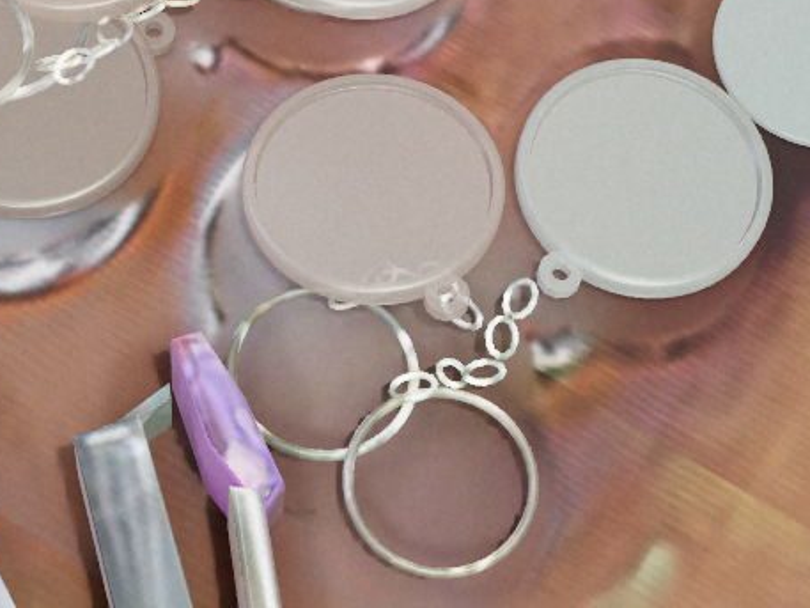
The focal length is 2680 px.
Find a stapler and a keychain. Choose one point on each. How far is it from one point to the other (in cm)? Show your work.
Stapler: pixel (222, 408), depth ~ 39.0 cm
Keychain: pixel (390, 153), depth ~ 42.8 cm
Gap in the image plane ~ 4.6 cm
Depth gap = 42.8 - 39.0 = 3.8 cm
Total distance = sqrt(gap in the image plane**2 + depth gap**2) = sqrt(4.6**2 + 3.8**2) = 6.0 cm
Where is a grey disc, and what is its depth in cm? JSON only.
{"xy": [784, 68], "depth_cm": 44.2}
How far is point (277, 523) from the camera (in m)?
0.403
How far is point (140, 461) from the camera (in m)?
0.387
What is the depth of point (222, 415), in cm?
39.0
